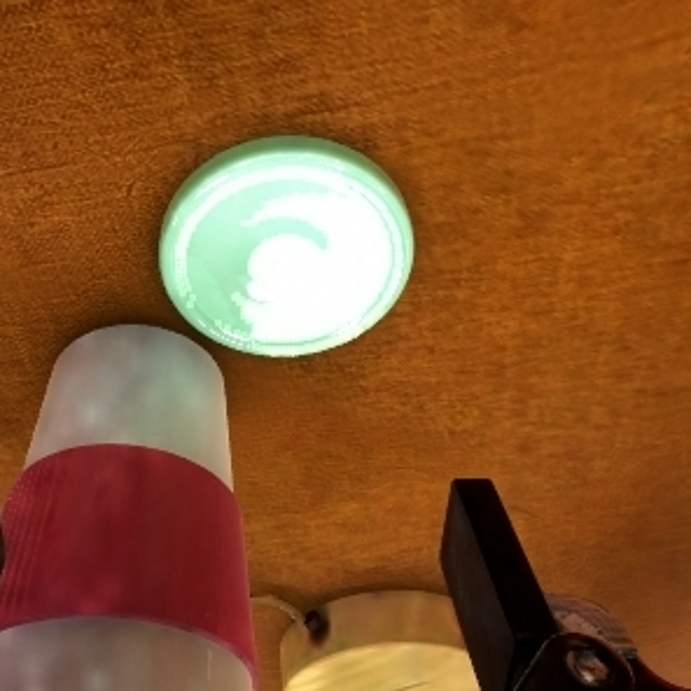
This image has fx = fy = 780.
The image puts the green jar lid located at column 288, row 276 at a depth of 26.3 centimeters.
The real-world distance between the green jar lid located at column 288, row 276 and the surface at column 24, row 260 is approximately 9.2 centimeters.
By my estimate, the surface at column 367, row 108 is 23.6 centimeters from the camera.
